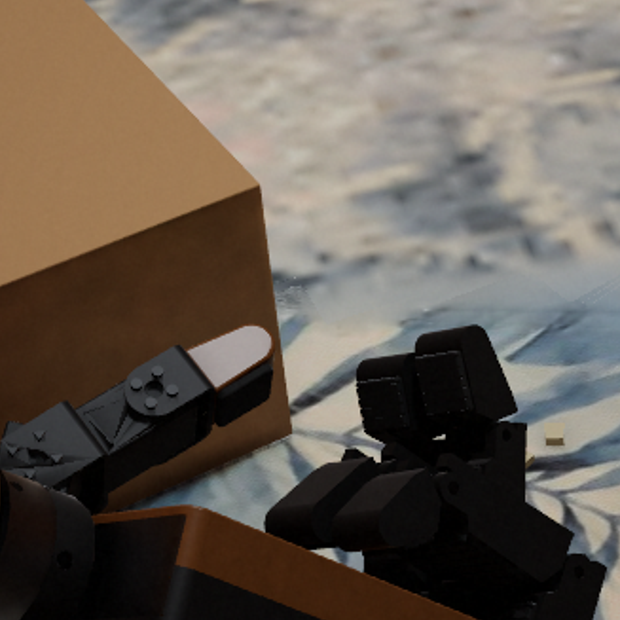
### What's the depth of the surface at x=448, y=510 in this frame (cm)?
73.3 cm

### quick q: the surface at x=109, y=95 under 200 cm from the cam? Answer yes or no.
yes

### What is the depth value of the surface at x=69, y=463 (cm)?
79.7 cm

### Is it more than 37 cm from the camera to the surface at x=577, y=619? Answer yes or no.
yes

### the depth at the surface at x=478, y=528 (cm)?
73.2 cm

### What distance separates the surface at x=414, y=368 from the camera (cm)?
84.0 cm

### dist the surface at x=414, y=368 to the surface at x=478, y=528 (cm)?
11.7 cm

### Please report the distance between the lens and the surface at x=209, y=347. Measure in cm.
83.1 cm

